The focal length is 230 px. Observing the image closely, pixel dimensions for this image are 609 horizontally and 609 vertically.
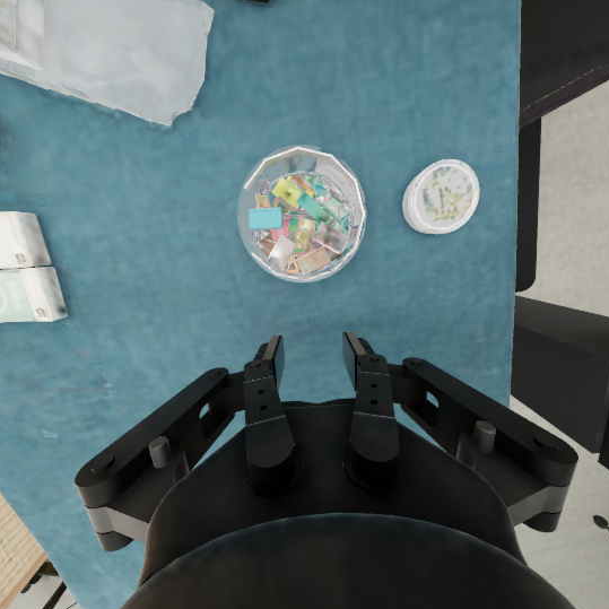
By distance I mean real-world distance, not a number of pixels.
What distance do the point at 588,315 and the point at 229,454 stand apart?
0.609 meters

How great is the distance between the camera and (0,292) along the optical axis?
231mm

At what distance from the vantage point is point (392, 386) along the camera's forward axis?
0.350 ft

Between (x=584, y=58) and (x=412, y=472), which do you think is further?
(x=584, y=58)

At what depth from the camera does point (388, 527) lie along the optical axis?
0.026 m

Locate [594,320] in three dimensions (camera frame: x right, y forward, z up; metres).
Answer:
(0.481, 0.371, -0.025)

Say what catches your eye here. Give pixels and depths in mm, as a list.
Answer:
- binder clip (266, 218): 179 mm

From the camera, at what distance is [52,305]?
0.240 m

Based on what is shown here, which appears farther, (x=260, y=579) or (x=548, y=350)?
(x=548, y=350)

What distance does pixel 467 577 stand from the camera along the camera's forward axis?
23 mm

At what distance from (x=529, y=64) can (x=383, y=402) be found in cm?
53.4

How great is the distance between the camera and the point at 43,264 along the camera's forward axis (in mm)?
235

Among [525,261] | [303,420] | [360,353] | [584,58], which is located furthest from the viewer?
[525,261]

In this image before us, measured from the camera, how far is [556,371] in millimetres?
337

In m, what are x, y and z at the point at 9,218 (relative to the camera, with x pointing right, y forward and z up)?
(-0.270, 0.214, 0.079)

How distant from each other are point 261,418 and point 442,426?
70mm

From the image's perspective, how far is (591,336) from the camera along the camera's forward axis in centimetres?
32.8

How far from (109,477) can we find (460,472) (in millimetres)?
91
